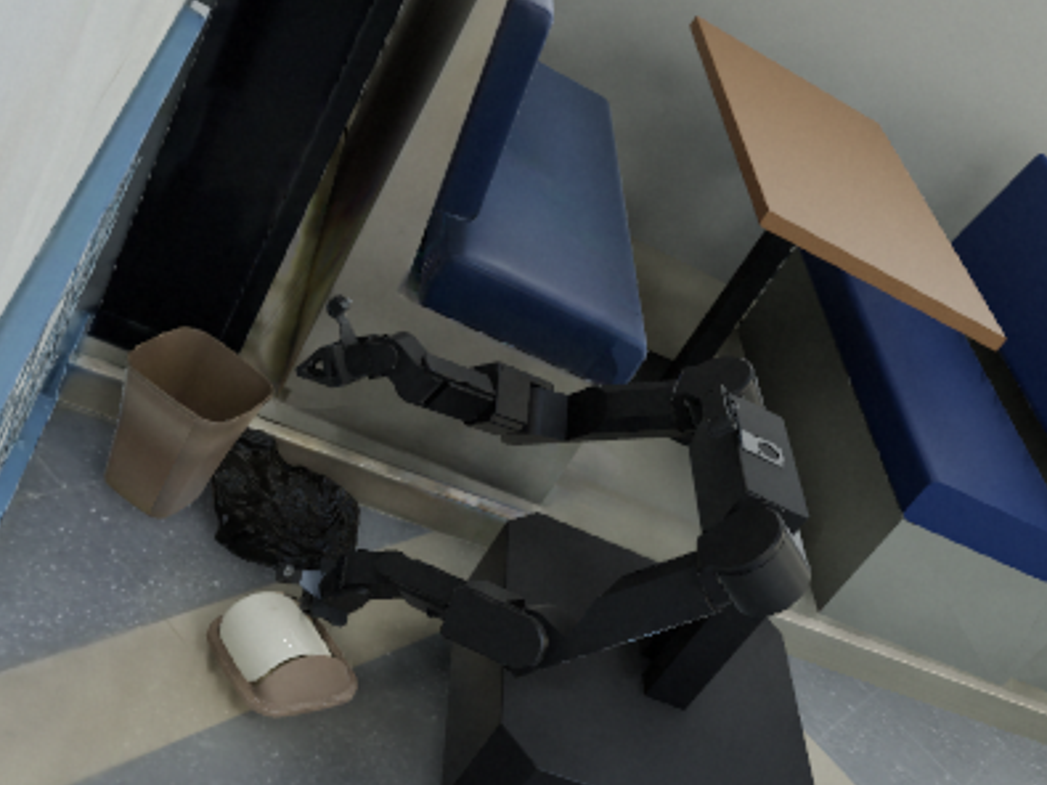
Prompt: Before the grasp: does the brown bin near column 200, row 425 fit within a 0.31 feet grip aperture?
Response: No

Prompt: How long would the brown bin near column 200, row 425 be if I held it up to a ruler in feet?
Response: 1.0 feet

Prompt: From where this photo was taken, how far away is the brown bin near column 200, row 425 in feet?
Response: 6.6 feet

